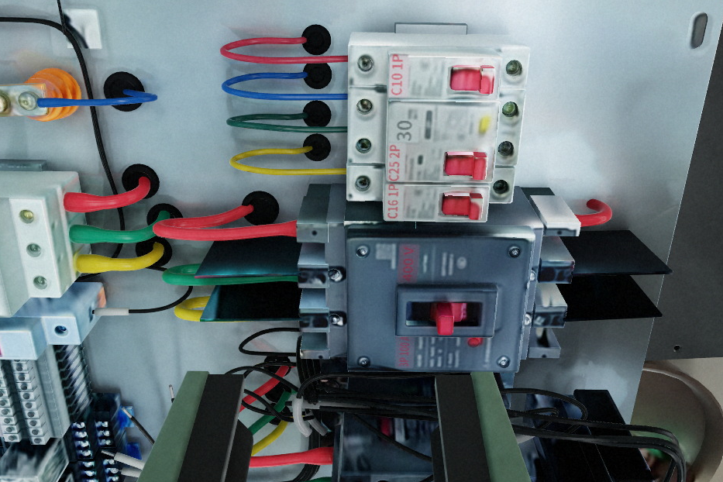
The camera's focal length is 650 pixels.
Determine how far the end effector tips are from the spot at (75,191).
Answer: 0.255m
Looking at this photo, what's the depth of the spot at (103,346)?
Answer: 0.395m
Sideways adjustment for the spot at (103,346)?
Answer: 0.156m to the left
